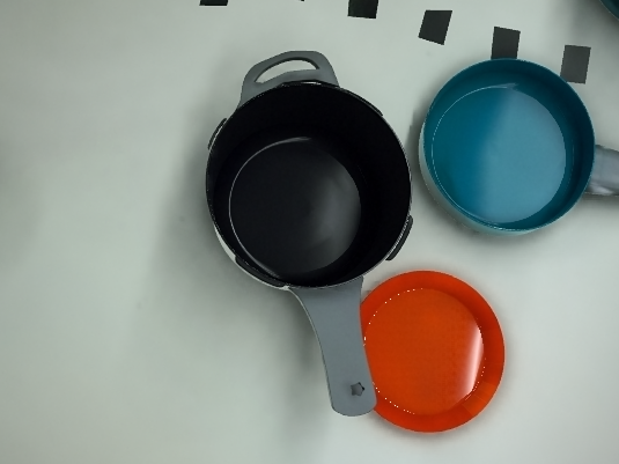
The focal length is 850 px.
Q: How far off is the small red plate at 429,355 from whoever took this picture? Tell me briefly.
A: The small red plate at 429,355 has a depth from the camera of 53.4cm.
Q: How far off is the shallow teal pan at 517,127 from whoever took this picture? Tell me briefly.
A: The shallow teal pan at 517,127 has a depth from the camera of 56.5cm.
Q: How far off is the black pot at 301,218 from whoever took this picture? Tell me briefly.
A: The black pot at 301,218 has a depth from the camera of 53.9cm.
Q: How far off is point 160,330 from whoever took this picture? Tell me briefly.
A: Point 160,330 has a depth from the camera of 53.1cm.
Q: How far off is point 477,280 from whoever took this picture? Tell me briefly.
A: Point 477,280 has a depth from the camera of 54.6cm.
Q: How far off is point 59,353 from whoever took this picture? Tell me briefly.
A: Point 59,353 has a depth from the camera of 52.5cm.
